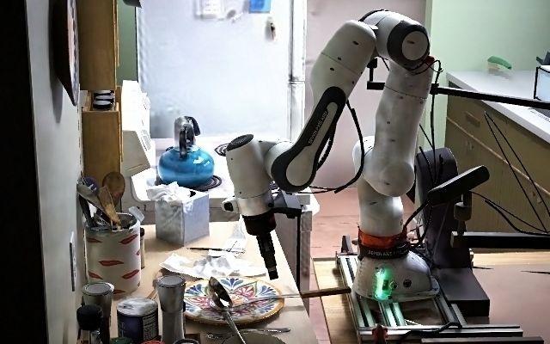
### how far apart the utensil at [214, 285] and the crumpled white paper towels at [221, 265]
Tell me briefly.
Roughly 0.23 m.

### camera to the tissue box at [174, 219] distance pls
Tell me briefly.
2.60 m.

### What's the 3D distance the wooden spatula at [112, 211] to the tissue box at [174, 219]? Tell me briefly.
Looks like 0.40 m.

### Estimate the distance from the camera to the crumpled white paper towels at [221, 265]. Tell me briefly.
Estimated at 2.45 m.

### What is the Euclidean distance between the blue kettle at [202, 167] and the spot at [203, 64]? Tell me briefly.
0.75 m or so.

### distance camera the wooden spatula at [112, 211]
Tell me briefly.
Roughly 2.21 m from the viewpoint.

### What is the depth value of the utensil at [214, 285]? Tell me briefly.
About 2.22 m from the camera.

